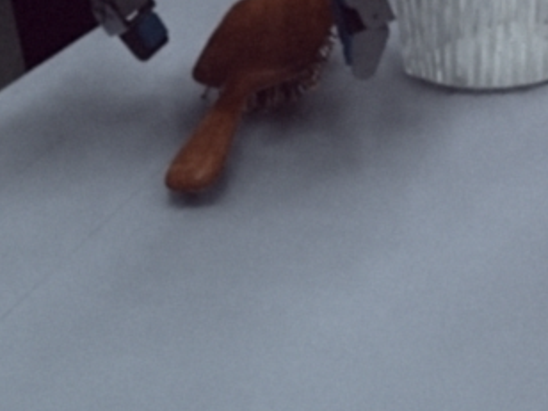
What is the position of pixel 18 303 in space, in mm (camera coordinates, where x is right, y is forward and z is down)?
(-124, 510, 48)

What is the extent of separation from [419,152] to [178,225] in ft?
0.471

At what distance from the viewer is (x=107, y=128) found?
0.695 m

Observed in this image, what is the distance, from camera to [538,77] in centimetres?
66.5

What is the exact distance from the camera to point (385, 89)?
0.696 metres

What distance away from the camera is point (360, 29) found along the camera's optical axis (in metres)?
0.588

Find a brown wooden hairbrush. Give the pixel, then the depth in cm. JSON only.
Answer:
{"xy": [235, 54], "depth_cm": 67.3}

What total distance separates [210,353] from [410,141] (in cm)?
21.9

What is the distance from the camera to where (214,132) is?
59.8 cm

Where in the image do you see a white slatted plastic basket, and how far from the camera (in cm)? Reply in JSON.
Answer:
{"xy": [465, 63], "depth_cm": 66.1}

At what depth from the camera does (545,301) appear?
465mm

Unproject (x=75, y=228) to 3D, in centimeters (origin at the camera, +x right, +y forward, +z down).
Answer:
(-10.8, 57.3, 1.3)

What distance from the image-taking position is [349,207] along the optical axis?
1.834 ft

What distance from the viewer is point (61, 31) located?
7.432ft
